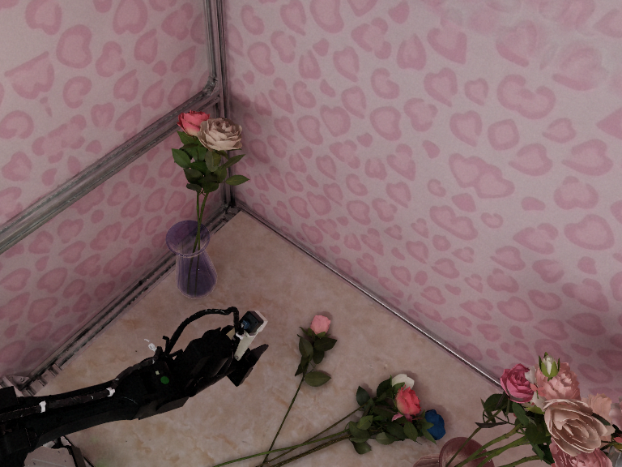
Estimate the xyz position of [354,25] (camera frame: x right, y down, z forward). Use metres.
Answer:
(0.073, -0.353, 0.829)

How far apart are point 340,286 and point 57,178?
2.374ft

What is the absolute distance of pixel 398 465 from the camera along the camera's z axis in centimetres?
104.3

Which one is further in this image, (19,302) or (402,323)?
(402,323)

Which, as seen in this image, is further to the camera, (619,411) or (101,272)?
(101,272)

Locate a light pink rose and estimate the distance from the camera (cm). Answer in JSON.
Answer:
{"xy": [322, 321], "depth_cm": 118.4}

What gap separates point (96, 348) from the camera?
1125mm

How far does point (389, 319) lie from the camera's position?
1.24 metres

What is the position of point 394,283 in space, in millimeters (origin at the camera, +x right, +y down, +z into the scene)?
(207, 126, 1223)

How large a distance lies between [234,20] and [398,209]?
51.6 centimetres

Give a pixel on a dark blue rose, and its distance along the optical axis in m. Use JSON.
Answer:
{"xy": [431, 426], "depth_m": 1.042}

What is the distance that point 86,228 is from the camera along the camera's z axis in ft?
3.40

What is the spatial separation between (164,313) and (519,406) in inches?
32.81

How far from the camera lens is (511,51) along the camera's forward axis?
70.6cm

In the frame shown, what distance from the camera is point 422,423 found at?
1061mm

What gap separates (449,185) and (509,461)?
0.63 meters

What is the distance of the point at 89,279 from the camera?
3.746ft

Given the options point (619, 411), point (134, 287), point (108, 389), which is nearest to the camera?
point (619, 411)

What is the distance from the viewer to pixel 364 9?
79.9 cm

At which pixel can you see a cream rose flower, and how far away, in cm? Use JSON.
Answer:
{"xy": [213, 130], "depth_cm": 91.5}
